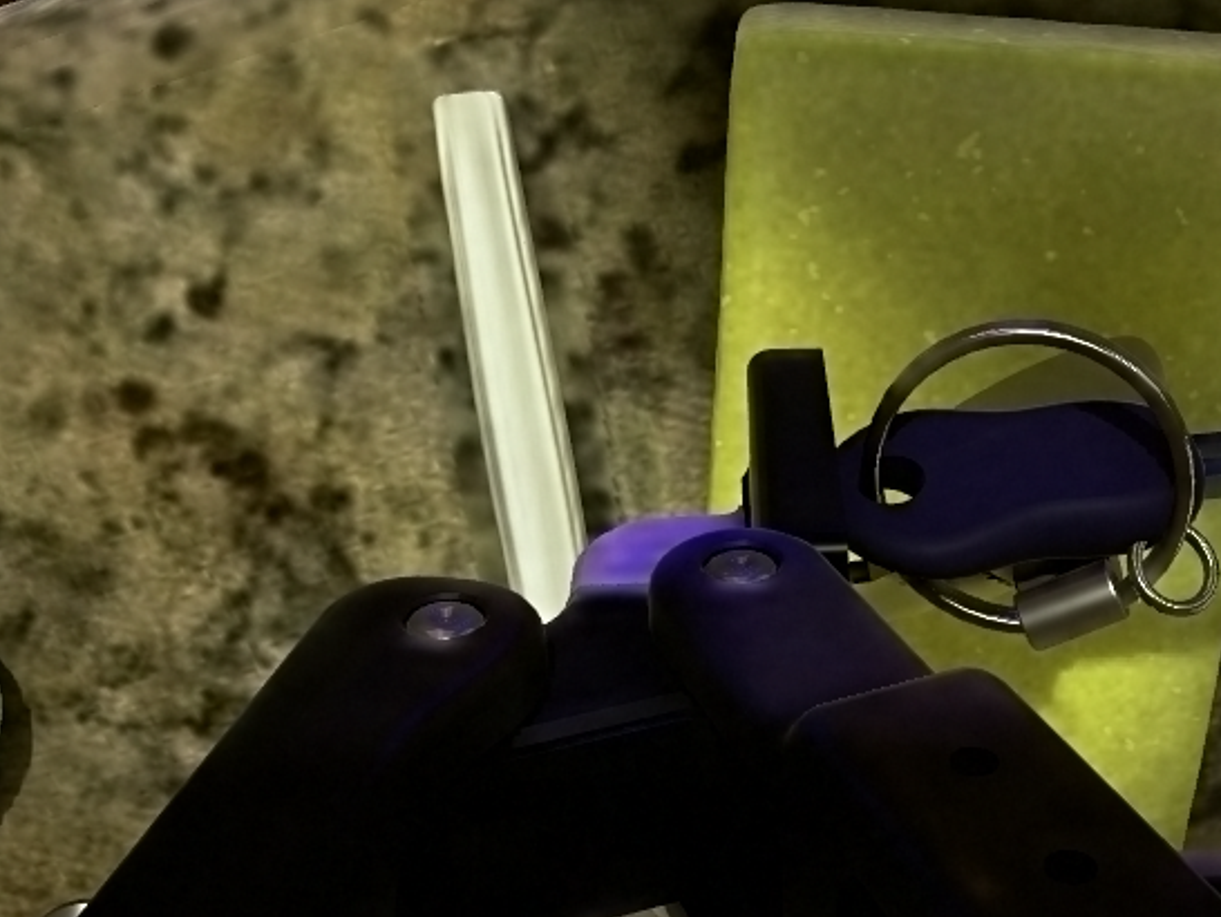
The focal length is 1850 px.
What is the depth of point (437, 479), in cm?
25.1
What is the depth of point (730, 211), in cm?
21.4
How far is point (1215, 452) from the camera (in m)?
0.158
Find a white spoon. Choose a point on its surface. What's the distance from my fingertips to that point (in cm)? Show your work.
Where the fingertips would meet: pixel (1140, 429), depth: about 16.8 cm
White spoon: pixel (524, 390), depth: about 24.1 cm
Ahead = object depth - fingertip depth = 24.1 - 16.8 = 7.3 cm
Right of the fingertips: about -6.6 cm
Down from the fingertips: about -0.5 cm
Distance = sqrt(ahead^2 + right^2 + down^2) = sqrt(7.3^2 + (-6.6)^2 + (-0.5)^2) = 9.9 cm
